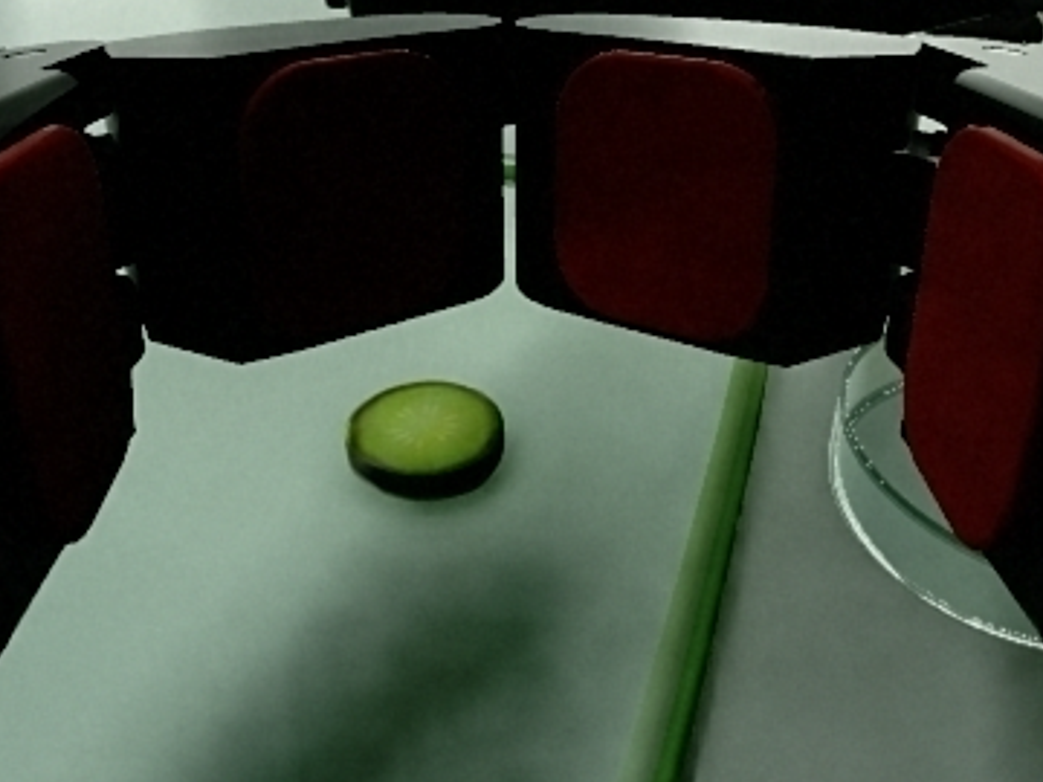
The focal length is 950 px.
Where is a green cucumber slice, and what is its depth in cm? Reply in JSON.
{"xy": [427, 444], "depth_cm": 18.2}
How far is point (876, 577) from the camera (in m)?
0.166
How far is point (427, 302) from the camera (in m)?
0.123
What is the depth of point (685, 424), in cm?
19.9
